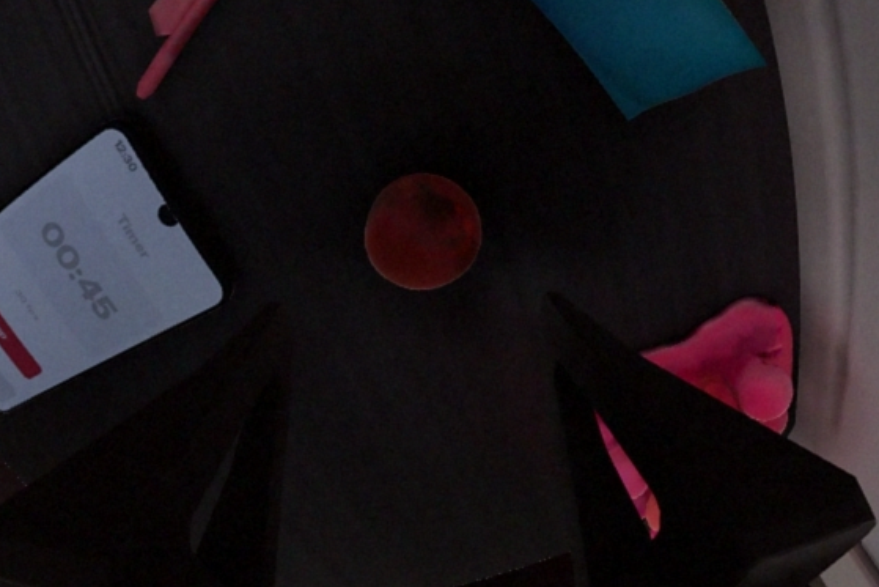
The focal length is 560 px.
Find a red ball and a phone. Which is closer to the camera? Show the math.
Red ball: pixel (414, 217), depth ≈ 14.4 cm
Phone: pixel (19, 273), depth ≈ 16.5 cm
Compare the depths: 14.4 < 16.5
Answer: red ball
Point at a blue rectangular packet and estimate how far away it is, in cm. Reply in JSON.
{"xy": [599, 2], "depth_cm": 12.0}
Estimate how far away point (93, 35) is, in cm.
14.5
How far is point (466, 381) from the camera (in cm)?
19.7
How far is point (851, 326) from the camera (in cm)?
15.7
